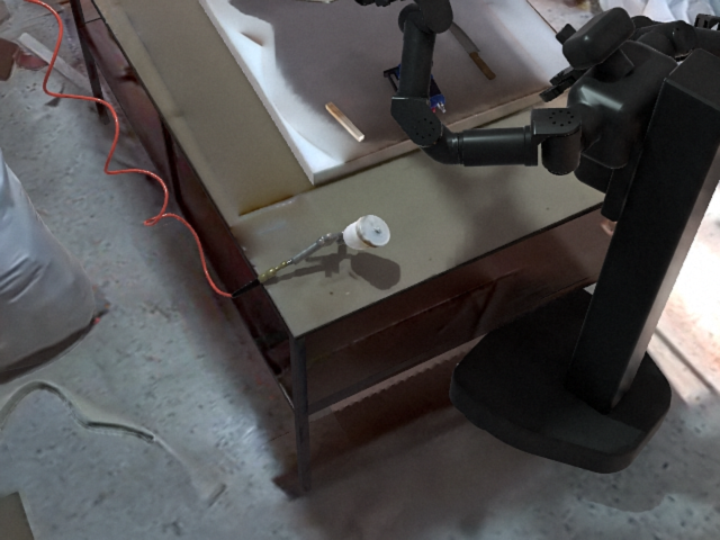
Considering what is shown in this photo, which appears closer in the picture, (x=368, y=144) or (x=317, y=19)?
(x=368, y=144)

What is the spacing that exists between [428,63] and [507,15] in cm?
98.0

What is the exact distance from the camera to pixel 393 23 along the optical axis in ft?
10.75

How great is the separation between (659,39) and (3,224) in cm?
193.9

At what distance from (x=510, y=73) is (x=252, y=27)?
0.79 m

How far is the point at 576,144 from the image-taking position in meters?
2.38

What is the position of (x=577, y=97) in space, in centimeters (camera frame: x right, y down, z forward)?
(49.3, -39.1, 244.0)

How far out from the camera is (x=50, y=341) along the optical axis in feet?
11.73

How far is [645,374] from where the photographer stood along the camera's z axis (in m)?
3.38

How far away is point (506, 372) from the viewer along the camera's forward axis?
3369mm

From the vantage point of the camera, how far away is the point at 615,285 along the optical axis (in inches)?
112.10

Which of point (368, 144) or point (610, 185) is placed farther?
point (368, 144)

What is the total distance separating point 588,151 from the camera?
2.52 metres

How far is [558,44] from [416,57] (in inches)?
37.85

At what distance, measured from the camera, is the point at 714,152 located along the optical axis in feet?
7.67

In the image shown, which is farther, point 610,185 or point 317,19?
point 317,19

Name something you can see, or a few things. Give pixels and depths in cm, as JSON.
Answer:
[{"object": "red air hose", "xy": [53, 59], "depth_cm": 236.7}, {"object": "spray gun", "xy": [339, 239], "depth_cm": 277.7}, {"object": "long knife", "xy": [461, 36], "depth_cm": 323.6}, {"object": "wooden batten", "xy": [352, 129], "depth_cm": 298.6}]

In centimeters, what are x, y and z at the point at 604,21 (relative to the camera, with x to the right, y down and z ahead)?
(54.6, -55.4, 240.5)
